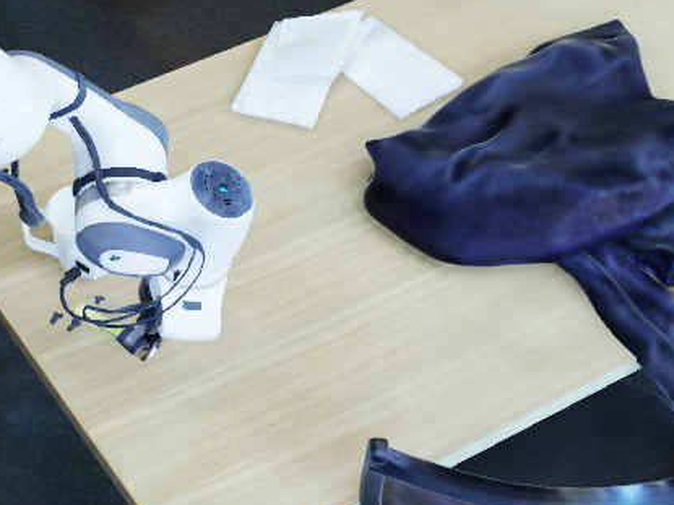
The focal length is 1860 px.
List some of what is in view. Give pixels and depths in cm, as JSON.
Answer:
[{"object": "white paper napkin", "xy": [374, 59], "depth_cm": 261.5}, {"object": "dark blue jacket", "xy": [530, 143], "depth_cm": 241.9}]

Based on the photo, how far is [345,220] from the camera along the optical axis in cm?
239.4

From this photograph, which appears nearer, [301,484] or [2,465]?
[301,484]

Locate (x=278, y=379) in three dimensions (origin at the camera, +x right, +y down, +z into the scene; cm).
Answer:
(-6.9, 15.0, 220.2)

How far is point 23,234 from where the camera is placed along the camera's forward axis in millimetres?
2367

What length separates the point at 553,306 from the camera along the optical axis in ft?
7.518

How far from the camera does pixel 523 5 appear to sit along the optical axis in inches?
106.95

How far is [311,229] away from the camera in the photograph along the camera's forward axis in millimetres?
2380

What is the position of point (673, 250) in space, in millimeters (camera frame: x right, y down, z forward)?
(415, -2, 2296)

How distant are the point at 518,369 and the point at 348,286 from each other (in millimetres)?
243

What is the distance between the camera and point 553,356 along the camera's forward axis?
2.233 metres

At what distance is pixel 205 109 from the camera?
8.343 ft

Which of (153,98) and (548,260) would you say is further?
(153,98)

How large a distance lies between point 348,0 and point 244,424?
1.914 metres

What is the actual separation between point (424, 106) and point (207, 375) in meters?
0.564

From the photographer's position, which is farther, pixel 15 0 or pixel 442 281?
pixel 15 0

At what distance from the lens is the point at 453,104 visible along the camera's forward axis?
2489 millimetres

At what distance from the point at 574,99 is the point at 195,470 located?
77.2cm
